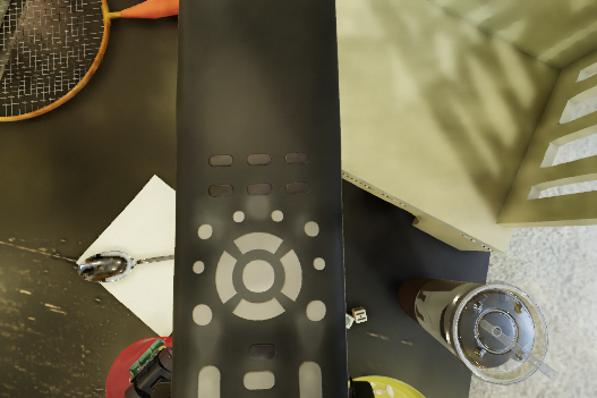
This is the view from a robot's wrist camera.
> How far away from the fingertips is the silver spoon at (105, 268)? Measure in centimetres. Just the number.
38.9
> How far is the drinking straw at (547, 371) from the end of the gripper fingers? Measure in centimetres. Just the number.
24.2
